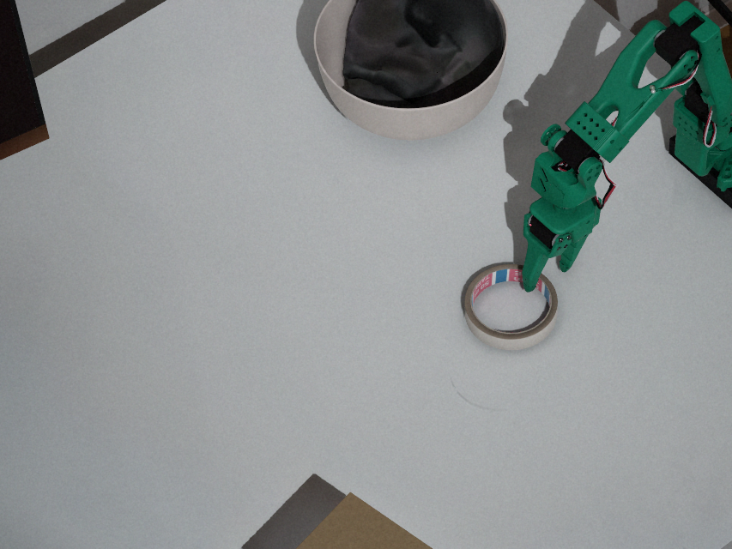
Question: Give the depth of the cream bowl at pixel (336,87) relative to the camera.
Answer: 2.60 m

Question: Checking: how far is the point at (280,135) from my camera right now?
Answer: 2.68 m

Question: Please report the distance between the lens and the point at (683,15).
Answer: 2.40 m

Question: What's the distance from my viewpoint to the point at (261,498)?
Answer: 2.41 m

